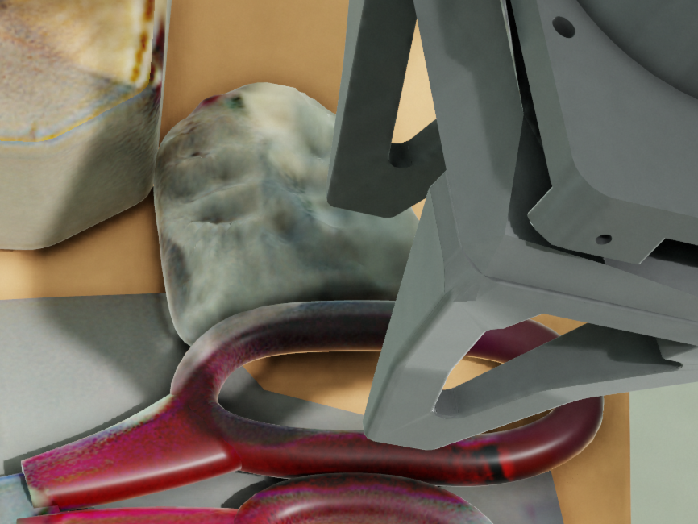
Question: Can you tell if the spot at pixel [680, 164] is closer to the camera than the spot at pixel [629, 509]? Reply YES or NO.
Answer: YES

Question: What distance separates the spot at pixel [389, 262] from the camera?
Answer: 22.4 inches

Question: Less than 30 inches between the lens and the spot at pixel [658, 253]? Reply YES or NO.
Answer: YES

Question: How much more distant from the viewpoint is the spot at pixel [244, 120] than the spot at pixel [588, 394]?
Answer: 5.2 inches

Question: Looking at this photo, what's the depth of the spot at pixel [595, 185]?
Answer: 15.0 inches

Question: how far away is the spot at pixel [680, 164] from the spot at pixel [629, 509]
Answer: 6.7 inches

